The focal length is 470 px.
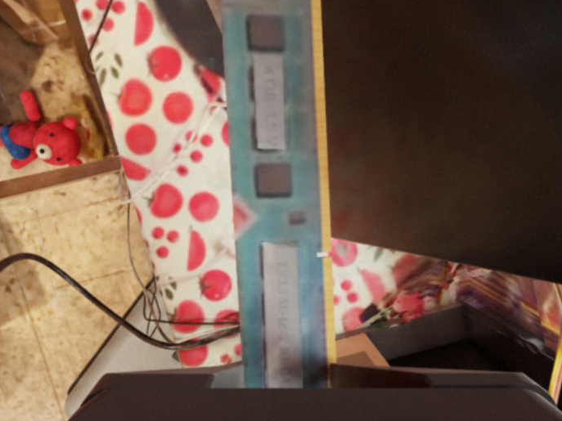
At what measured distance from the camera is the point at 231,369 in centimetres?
10.1

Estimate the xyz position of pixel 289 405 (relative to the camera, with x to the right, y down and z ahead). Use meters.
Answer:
(0.001, 0.028, 0.067)

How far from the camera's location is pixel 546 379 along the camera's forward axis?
41.7 cm

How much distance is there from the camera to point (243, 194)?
0.14 metres

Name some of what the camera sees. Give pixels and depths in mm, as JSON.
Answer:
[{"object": "blue ram stick", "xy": [258, 91], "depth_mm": 134}, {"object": "plush teddy bear", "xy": [60, 135], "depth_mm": 1095}]

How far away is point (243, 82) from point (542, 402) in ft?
0.34

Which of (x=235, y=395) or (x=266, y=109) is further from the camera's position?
(x=266, y=109)

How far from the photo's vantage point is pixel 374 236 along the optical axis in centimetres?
23.6

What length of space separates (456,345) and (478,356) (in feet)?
0.12

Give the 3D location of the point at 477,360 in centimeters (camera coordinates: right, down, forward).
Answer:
(20.3, 15.6, 50.2)

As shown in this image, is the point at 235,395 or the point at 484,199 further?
the point at 484,199

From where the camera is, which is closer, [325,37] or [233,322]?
[325,37]

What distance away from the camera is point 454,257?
0.18m

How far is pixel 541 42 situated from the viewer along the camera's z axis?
10.7 centimetres

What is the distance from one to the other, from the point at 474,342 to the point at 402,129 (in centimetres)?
44.1

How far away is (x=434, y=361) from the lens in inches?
20.33

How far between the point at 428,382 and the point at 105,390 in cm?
4.9

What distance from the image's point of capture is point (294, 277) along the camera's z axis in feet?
0.46
